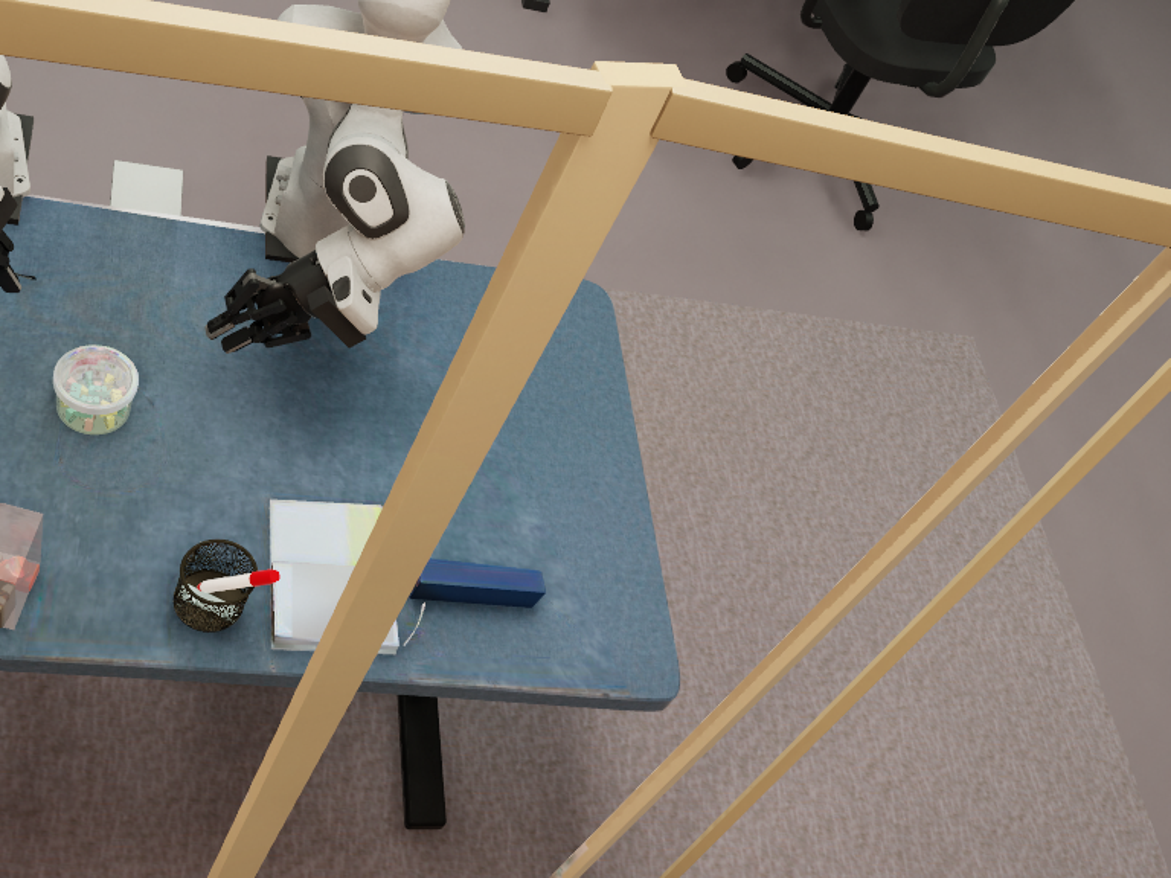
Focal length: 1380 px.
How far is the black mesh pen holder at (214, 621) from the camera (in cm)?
165.6
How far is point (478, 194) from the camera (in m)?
3.315
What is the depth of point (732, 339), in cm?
331.8
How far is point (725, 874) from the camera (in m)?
2.499
